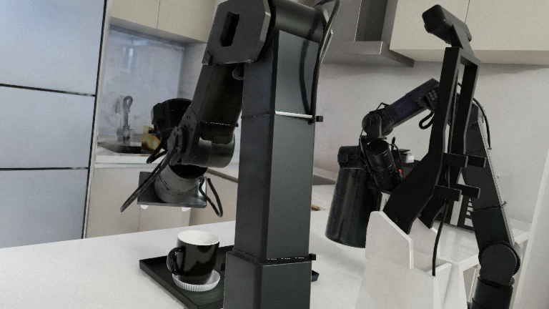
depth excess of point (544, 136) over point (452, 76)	1.4 meters
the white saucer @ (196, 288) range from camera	0.8 meters
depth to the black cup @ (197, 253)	0.8 meters
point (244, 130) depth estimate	0.4 meters
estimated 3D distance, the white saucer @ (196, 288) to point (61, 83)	1.6 meters
